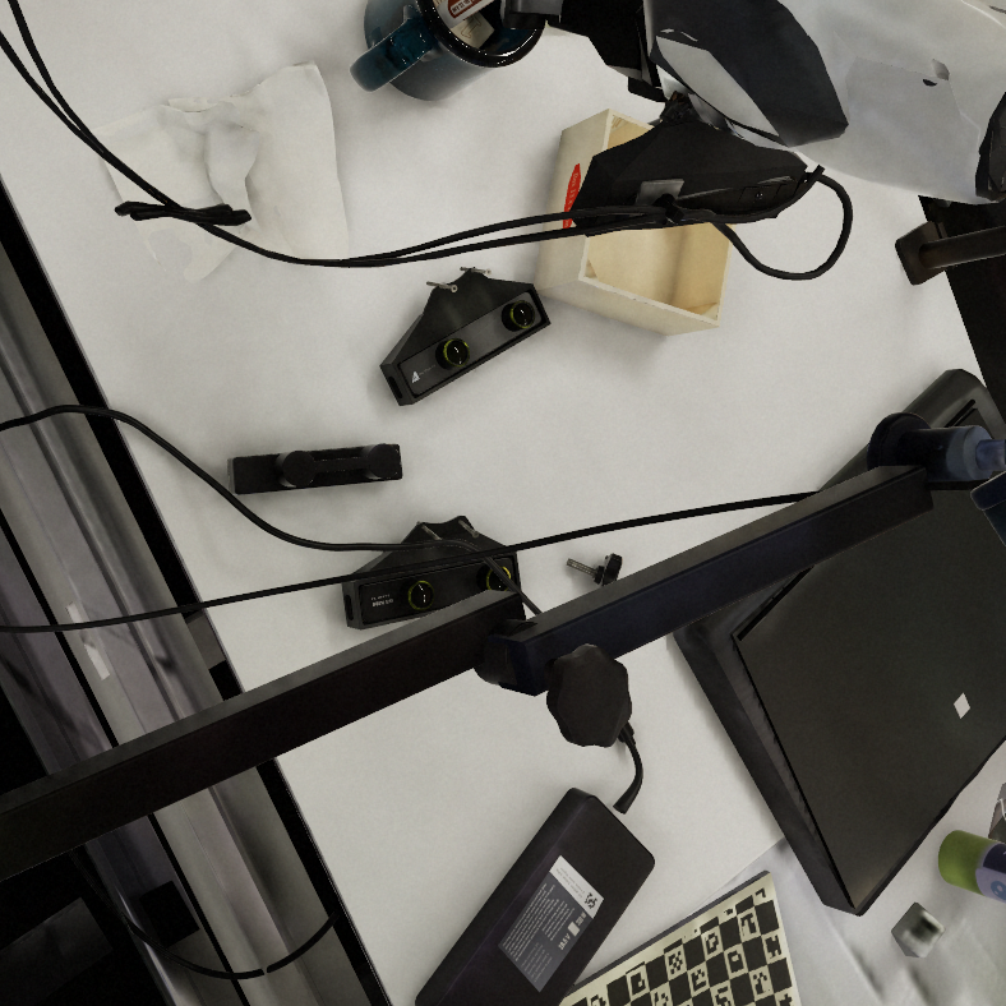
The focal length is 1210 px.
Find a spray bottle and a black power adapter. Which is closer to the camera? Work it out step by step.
Spray bottle: pixel (981, 875), depth: about 103.9 cm
Black power adapter: pixel (469, 1005), depth: about 84.3 cm
Comparison: 84.3 < 103.9
Closer: black power adapter
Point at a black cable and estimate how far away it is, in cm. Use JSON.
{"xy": [162, 441], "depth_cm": 79.1}
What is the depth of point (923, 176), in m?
0.473
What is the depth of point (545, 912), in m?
0.872
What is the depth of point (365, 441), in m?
0.862
